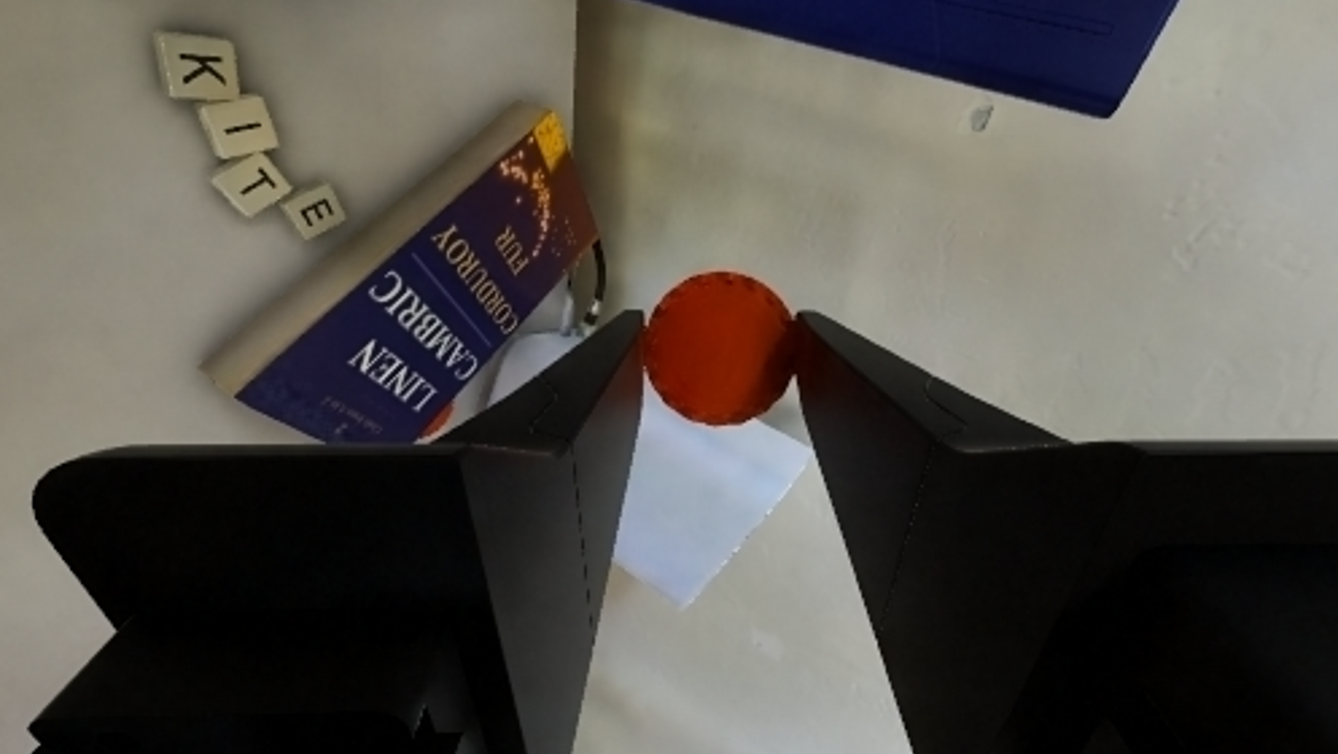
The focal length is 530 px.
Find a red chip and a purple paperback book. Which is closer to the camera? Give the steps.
Red chip: at (722, 354), depth ≈ 11.0 cm
Purple paperback book: at (415, 332), depth ≈ 26.4 cm
Comparison: 11.0 < 26.4
Closer to the camera: red chip
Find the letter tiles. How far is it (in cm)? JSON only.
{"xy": [214, 74], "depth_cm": 17.7}
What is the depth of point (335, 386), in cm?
23.7
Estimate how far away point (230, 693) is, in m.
0.04
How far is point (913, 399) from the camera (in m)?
0.07
